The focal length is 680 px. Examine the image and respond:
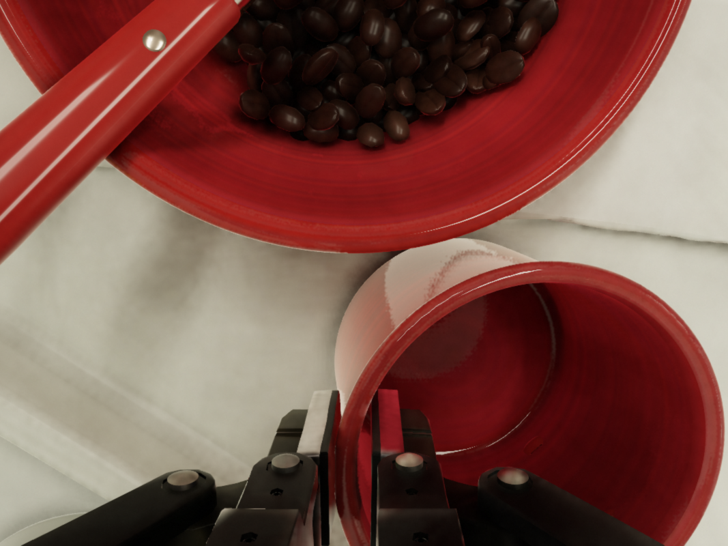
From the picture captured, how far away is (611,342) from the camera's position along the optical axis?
0.19 metres

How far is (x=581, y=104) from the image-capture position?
6.46 inches

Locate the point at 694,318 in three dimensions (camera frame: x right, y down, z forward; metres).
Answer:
(0.118, 0.016, 0.239)

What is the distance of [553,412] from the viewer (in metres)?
0.23

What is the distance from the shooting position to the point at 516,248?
0.743 feet

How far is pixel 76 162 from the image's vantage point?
135 millimetres

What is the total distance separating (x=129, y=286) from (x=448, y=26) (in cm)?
12.4

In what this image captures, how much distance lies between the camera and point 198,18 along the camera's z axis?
0.14 meters

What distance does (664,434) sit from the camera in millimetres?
172

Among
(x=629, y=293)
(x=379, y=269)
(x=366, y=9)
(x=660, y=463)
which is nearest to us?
(x=629, y=293)

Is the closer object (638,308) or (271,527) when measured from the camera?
(271,527)

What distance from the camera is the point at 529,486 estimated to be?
12.0 cm

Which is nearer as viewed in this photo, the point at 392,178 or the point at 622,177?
the point at 392,178

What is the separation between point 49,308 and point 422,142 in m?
0.12

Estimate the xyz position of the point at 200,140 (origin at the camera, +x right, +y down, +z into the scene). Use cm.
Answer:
(-4.1, -3.3, 17.0)

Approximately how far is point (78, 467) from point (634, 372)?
159 millimetres

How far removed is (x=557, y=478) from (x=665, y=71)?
13.3 centimetres
